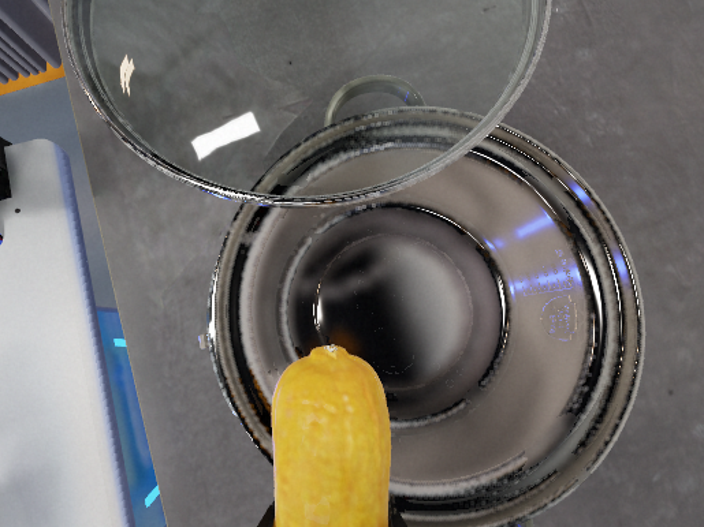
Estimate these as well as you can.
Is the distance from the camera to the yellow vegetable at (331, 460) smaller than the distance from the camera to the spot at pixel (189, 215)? yes
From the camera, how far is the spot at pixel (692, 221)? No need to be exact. It's roughly 34 centimetres from the lens.
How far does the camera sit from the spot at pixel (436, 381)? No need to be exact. About 24 centimetres.
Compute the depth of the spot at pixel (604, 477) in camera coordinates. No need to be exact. The depth is 28 centimetres.
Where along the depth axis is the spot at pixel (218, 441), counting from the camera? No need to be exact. Its depth is about 26 centimetres.
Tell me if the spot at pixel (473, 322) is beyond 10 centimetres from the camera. yes
